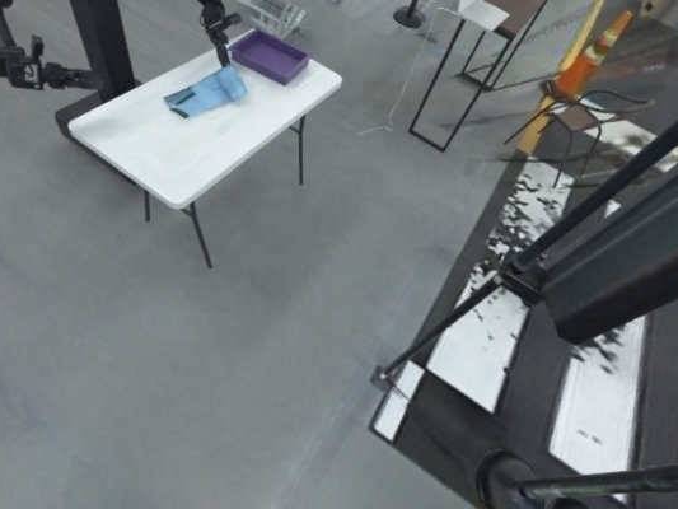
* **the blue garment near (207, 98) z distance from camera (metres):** 1.73
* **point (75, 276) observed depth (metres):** 1.92
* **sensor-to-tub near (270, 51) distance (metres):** 2.04
